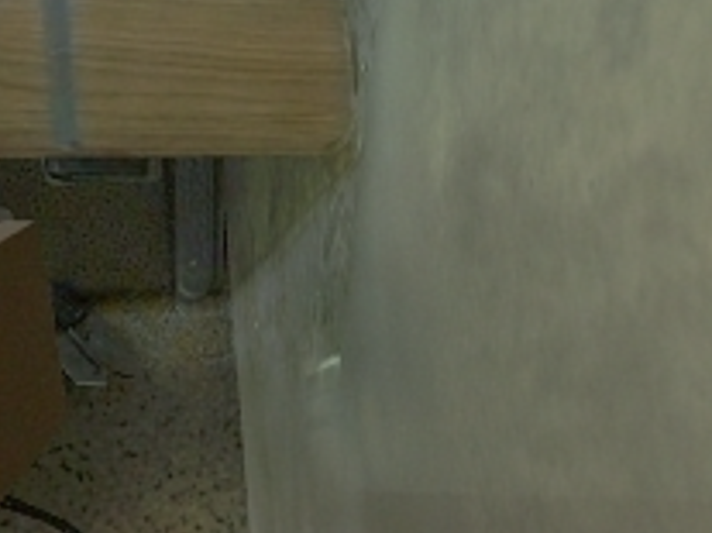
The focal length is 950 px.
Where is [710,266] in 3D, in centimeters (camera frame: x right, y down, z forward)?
(13.7, 0.0, 35.4)

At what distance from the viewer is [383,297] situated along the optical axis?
78.1 cm

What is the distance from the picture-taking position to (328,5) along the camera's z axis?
2.696 feet

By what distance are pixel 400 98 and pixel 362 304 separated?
8.13 inches

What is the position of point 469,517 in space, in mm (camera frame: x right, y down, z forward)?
(75, 164, 616)

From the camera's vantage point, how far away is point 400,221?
0.728m

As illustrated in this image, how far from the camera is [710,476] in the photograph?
36.0 cm

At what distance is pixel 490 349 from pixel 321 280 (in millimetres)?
438

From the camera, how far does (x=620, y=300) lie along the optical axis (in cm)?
42.0

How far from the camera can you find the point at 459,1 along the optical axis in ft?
1.944

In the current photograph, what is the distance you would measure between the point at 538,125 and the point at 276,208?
740 millimetres

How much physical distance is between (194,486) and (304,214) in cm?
67.3

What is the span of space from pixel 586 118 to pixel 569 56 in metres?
0.036

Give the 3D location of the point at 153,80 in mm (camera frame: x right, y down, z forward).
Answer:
(-156, -145, 772)

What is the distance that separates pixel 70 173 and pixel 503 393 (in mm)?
401

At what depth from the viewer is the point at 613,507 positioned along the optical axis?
434 millimetres

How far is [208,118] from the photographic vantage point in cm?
77.6

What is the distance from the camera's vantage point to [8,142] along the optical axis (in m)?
0.737
